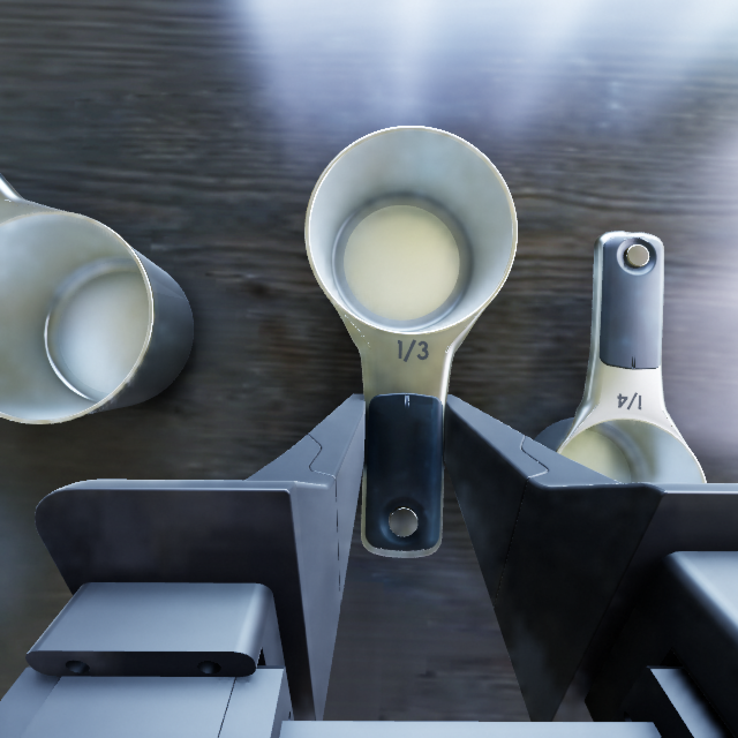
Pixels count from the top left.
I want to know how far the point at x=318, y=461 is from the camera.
Maybe 63 mm.

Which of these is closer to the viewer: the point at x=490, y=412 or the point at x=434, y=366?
The nearer one is the point at x=434, y=366.

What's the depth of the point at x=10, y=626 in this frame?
Close to 138 mm.

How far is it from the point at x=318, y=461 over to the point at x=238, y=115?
Straight line: 168 mm.

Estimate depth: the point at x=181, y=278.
145 mm or so.

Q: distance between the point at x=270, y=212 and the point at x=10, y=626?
~212 mm

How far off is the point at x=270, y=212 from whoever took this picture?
Around 147 mm.

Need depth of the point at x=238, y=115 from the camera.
149 mm from the camera.

